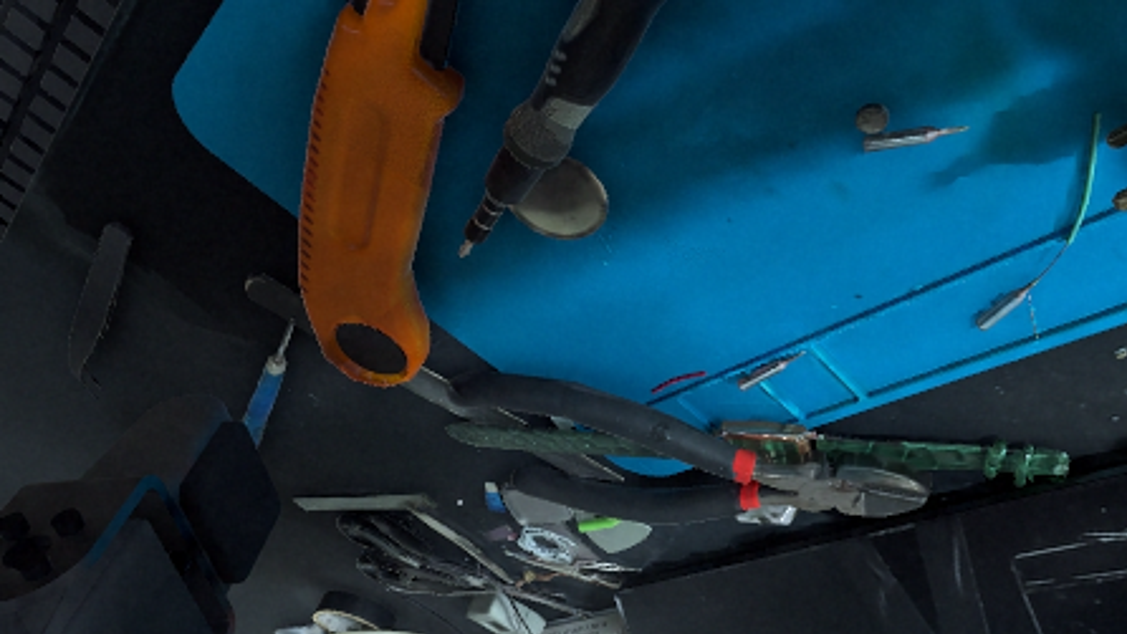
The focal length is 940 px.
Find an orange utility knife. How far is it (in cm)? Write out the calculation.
Location: (357, 221)
Edge pixels: (303, 177), (429, 194)
Apparent size = √((429 − 303)² + (194 − 177)²) = 127 px
True size ≈ 3.2 cm
Depth = focal length × true size ÷ apparent size = 940 × 3.2 ÷ 127 = 23.7 cm
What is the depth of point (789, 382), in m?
0.282
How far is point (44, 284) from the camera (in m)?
0.348
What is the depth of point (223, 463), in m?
0.155
